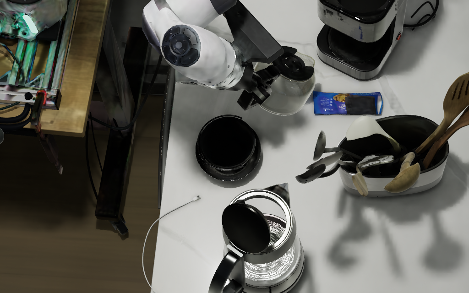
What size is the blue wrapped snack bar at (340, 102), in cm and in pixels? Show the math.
True span ≈ 14.0 cm
Endpoints: (313, 102), (382, 103)
Span in the image = sqrt((382 - 313)^2 + (103 - 102)^2) = 69 px
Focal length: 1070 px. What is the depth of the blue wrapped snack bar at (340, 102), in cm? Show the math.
Depth = focal length * true span / span in the image = 1070 * 14.0 / 69 = 217.1 cm
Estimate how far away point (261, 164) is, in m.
2.16
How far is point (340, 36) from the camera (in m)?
2.21
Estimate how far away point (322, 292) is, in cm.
204.6
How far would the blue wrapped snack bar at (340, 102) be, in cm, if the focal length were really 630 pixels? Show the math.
Depth = focal length * true span / span in the image = 630 * 14.0 / 69 = 127.8 cm
